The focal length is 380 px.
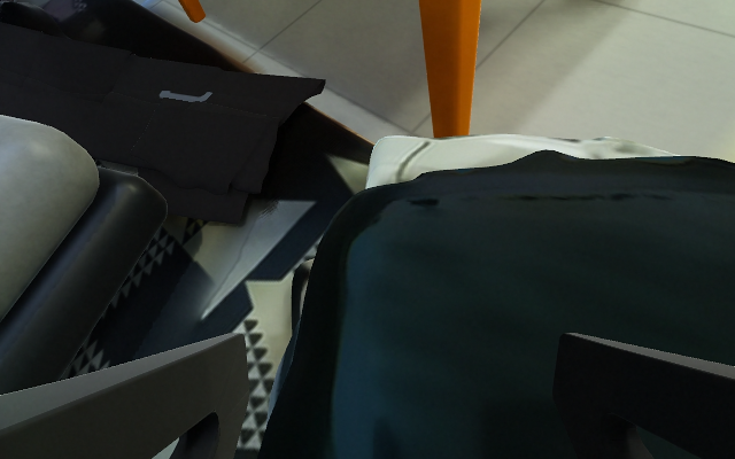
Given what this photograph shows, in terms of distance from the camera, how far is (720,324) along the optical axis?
0.188 m

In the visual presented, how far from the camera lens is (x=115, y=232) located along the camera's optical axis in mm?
354

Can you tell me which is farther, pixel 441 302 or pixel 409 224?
pixel 409 224

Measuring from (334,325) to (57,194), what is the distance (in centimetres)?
26.8

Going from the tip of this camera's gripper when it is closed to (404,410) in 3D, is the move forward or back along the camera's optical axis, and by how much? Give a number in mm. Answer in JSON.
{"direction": "forward", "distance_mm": 103}

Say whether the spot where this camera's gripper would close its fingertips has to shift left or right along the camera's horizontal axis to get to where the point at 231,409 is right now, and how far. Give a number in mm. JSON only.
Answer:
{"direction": "left", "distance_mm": 30}

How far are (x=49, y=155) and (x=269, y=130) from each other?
24.3cm

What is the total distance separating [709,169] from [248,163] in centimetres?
43.9

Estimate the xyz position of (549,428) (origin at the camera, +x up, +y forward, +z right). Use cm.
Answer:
(-9.1, 17.4, 8.3)

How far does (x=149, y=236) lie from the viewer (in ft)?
1.281

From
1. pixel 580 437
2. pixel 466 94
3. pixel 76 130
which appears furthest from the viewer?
pixel 76 130

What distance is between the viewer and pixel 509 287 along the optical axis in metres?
0.195

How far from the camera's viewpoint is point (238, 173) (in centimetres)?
47.8

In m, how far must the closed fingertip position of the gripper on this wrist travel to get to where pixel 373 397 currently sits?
0.119

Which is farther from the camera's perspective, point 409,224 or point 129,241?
point 129,241

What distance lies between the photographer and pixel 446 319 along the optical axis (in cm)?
18.9

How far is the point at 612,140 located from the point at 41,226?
436mm

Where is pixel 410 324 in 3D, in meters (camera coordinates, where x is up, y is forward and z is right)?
(-0.047, 0.189, 0.021)

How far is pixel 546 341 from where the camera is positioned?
185mm

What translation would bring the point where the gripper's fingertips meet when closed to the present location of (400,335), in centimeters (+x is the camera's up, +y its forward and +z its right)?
(-2.6, 11.4, 1.0)

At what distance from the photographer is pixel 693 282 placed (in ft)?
0.640

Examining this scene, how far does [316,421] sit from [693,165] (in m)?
0.265

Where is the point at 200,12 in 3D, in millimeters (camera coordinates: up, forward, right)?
(485, 849, -372)

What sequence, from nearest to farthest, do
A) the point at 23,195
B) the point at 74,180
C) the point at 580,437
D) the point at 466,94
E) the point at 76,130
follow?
the point at 580,437 → the point at 23,195 → the point at 74,180 → the point at 466,94 → the point at 76,130

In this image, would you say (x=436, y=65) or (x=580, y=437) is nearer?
(x=580, y=437)

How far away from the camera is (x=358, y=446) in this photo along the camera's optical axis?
17.5 cm

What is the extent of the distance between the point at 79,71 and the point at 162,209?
422 mm
